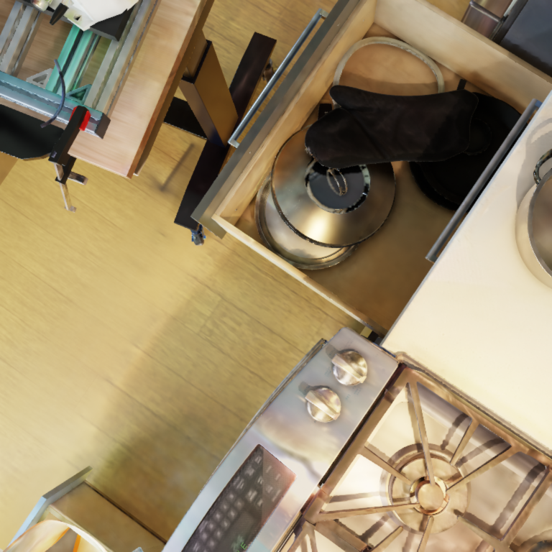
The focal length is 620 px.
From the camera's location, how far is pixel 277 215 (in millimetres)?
1440

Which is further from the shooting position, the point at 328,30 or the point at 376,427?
the point at 328,30

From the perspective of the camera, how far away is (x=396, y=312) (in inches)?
56.46

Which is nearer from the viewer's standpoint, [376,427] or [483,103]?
[376,427]

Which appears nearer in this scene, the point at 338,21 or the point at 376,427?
the point at 376,427

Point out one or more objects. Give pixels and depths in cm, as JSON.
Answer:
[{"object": "black oven mitt", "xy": [404, 136], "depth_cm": 136.7}, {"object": "range knob", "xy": [353, 365], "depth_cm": 95.3}, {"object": "drawer", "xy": [470, 198], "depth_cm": 105.9}, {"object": "pale grey ring", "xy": [385, 41], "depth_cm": 145.4}]

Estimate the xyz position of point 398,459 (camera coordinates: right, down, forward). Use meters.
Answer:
(0.195, 0.292, 0.988)

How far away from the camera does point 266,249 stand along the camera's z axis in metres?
1.276

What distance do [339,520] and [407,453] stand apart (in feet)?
0.502

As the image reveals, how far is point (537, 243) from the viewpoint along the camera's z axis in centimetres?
97.2

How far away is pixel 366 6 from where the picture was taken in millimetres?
1322

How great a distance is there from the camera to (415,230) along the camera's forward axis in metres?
1.443

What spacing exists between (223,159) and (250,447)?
3.351 ft

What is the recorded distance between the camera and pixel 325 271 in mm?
1452

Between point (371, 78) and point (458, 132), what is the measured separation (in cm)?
25.2

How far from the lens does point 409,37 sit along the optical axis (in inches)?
56.84

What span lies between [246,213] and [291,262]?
16.3 cm

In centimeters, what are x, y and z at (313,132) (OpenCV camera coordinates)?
(8.0, -31.0, 134.5)
